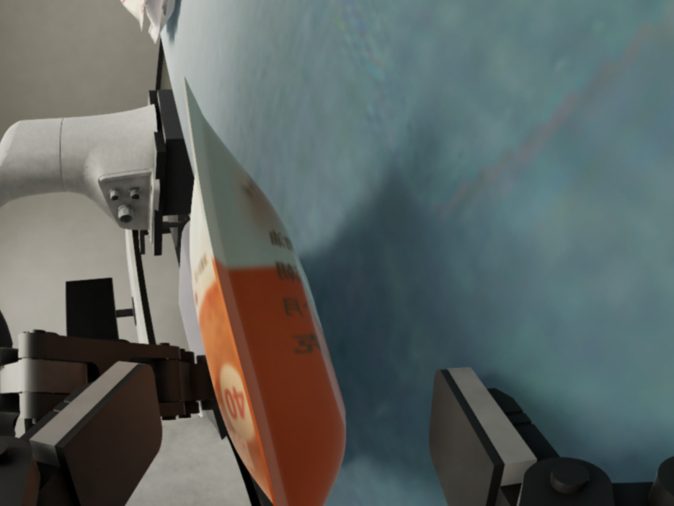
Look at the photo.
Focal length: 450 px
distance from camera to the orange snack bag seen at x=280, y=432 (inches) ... 3
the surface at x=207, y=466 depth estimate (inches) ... 12
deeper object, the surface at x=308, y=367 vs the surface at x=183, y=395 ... surface at x=183, y=395
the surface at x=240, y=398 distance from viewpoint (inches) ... 3
